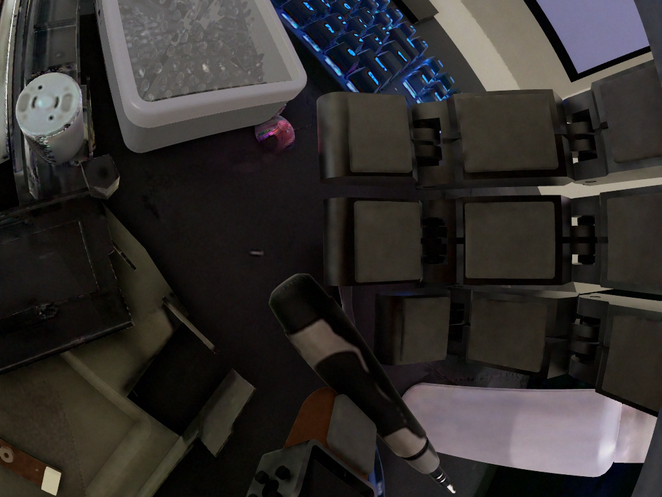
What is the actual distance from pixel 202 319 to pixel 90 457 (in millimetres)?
86

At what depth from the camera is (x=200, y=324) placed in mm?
140

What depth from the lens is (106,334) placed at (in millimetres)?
95

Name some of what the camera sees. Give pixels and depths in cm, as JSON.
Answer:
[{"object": "translucent white bottle", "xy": [510, 431], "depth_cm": 13.2}, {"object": "glossy pink rounded knob", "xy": [279, 138], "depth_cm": 17.7}, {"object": "translucent plastic case", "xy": [244, 35], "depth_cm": 13.2}]

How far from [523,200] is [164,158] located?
15.7 centimetres

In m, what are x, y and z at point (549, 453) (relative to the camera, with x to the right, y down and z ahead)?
(0.106, 0.100, 0.111)

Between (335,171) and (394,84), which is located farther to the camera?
(394,84)

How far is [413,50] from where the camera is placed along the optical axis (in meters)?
0.237

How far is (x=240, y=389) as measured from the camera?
114 mm

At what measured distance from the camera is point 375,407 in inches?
4.36

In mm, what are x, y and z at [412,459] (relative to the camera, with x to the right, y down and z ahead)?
(36, 93, 120)

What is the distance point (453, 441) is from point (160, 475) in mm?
155

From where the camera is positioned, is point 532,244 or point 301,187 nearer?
point 532,244

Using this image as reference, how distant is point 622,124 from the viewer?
0.210 ft

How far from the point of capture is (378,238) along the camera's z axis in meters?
0.103

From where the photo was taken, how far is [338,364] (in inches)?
4.16

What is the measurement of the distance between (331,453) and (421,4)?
1.568ft
